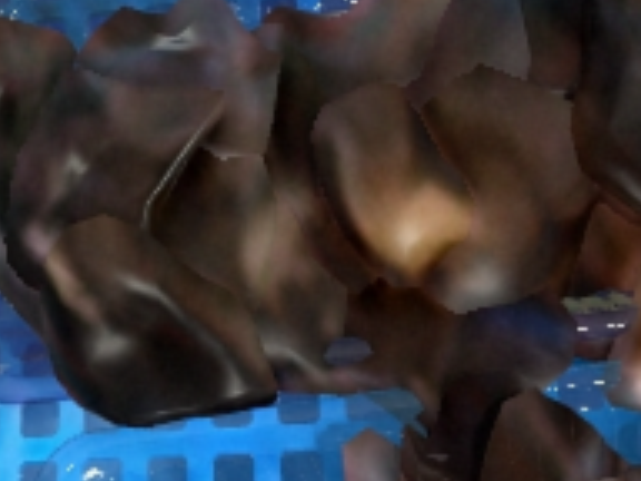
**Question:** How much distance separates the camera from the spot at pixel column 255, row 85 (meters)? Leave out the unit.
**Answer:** 0.366

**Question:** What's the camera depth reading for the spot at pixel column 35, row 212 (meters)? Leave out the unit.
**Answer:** 0.353

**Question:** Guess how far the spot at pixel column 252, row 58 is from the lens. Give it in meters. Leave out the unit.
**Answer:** 0.370

